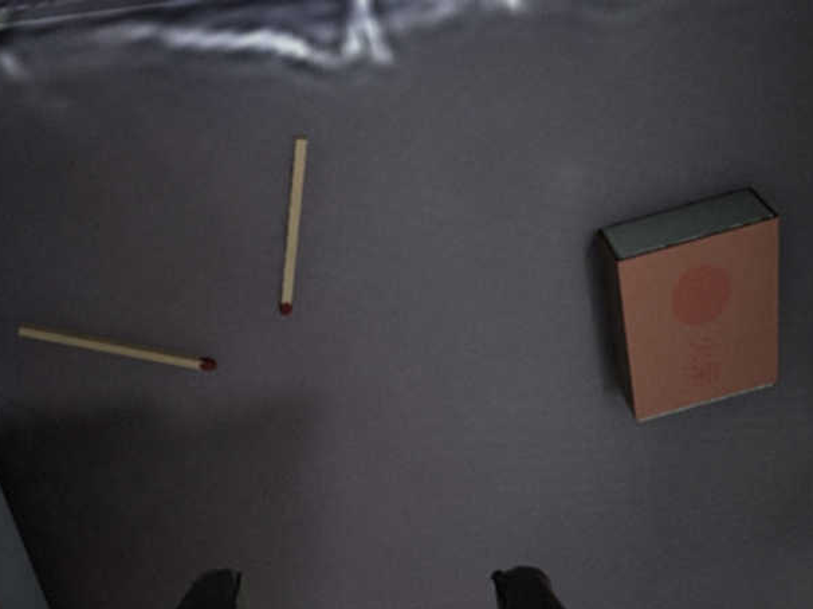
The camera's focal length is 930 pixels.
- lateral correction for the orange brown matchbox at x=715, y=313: Right
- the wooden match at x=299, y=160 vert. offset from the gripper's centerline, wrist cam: Up 2 centimeters
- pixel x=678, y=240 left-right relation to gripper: Right
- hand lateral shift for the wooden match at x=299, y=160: Left 2 centimeters
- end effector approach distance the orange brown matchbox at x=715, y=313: 10 centimeters
